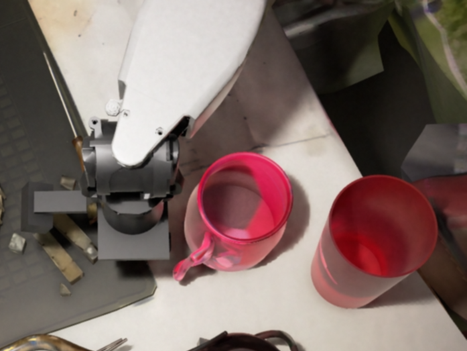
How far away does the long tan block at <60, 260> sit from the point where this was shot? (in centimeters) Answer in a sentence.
That's 97.1 cm.
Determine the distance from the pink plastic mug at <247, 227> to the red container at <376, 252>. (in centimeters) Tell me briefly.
About 13.7 cm, straight-line.
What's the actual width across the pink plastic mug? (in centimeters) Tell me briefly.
Looks like 10.0 cm.
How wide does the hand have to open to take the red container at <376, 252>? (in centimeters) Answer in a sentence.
It measures about 9.4 cm.
